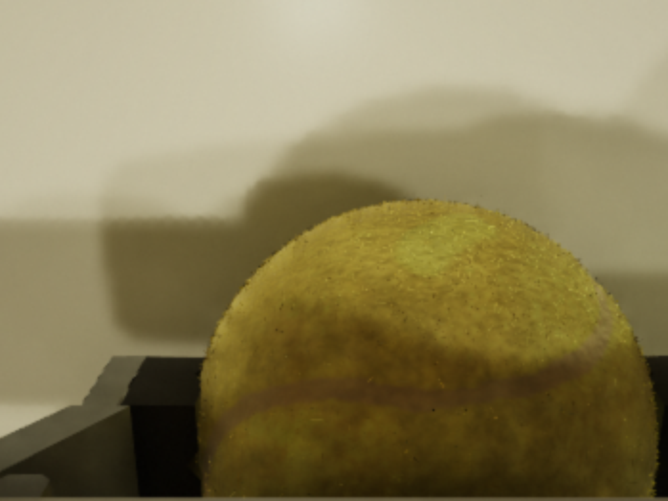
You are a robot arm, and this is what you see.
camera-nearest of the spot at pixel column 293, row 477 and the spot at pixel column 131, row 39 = spot at pixel column 293, row 477
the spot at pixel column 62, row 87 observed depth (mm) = 152
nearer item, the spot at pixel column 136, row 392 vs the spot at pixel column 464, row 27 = spot at pixel column 136, row 392
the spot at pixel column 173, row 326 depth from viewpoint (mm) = 166
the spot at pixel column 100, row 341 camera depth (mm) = 168
